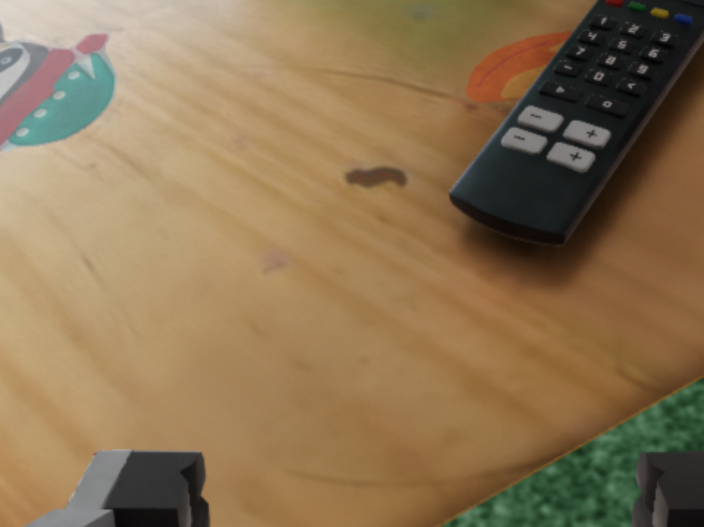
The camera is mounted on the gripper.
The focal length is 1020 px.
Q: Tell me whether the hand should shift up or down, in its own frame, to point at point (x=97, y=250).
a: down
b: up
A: a
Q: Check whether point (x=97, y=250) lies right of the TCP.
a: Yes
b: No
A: b
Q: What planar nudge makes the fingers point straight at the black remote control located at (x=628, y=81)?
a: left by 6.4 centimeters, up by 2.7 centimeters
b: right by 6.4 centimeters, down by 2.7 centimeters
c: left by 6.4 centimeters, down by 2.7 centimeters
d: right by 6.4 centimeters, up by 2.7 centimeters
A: d
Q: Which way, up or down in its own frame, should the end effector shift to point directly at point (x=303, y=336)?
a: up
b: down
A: b
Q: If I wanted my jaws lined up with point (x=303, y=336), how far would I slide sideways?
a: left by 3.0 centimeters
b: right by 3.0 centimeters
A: a
